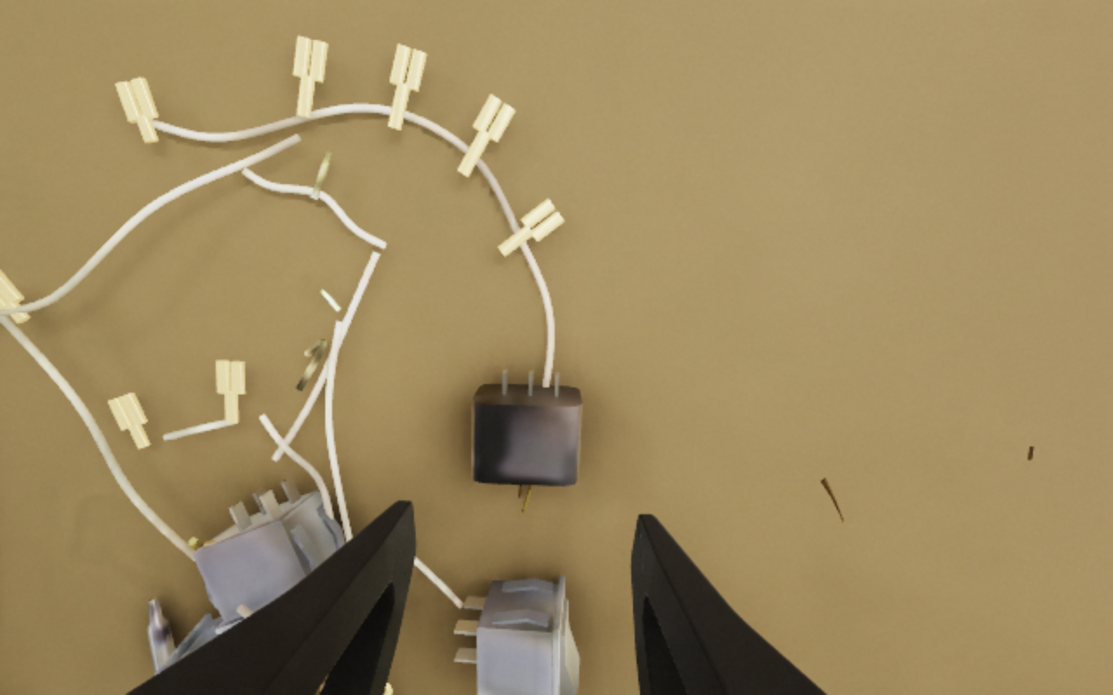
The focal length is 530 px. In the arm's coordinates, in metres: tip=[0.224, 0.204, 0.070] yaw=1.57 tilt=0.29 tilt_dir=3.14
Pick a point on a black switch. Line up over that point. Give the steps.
Black switch: pixel (531, 443)
Going straight down, the gripper lands at: (531, 473)
Error right in the image ≈ -0.001 m
Error up in the image ≈ 0.008 m
Image right, in the arm's axes = (cos(yaw), sin(yaw)) = (cos(1.57), sin(1.57)) = (0.001, 1.000)
Image up, in the arm's axes = (-sin(yaw), cos(yaw)) = (-1.000, 0.001)
Move = error right × image right + error up × image up = -0.001 × (0.001, 1.000) + 0.008 × (-1.000, 0.001) = (-0.008, -0.001) m
Target = tip + move = (0.224, 0.204) + (-0.008, -0.001) = (0.216, 0.203) m
Length of the move = √((-0.008)² + (-0.001)²) = 0.008 m
Lined up to begin with (within 0.02 m)? 0.008 < 0.02, so yes
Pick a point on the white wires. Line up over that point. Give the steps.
White wires: pixel (317, 72)
Going straight down, the gripper lands at: (531, 473)
Error right in the image ≈ -0.059 m
Error up in the image ≈ 0.096 m
Image right, in the arm's axes = (cos(yaw), sin(yaw)) = (cos(1.57), sin(1.57)) = (0.001, 1.000)
Image up, in the arm's axes = (-sin(yaw), cos(yaw)) = (-1.000, 0.001)
Move = error right × image right + error up × image up = -0.059 × (0.001, 1.000) + 0.096 × (-1.000, 0.001) = (-0.096, -0.059) m
Target = tip + move = (0.224, 0.204) + (-0.096, -0.059) = (0.128, 0.145) m
Length of the move = √((-0.096)² + (-0.059)²) = 0.113 m
Lined up to begin with (within 0.02 m)? 0.113 ≥ 0.02, so no
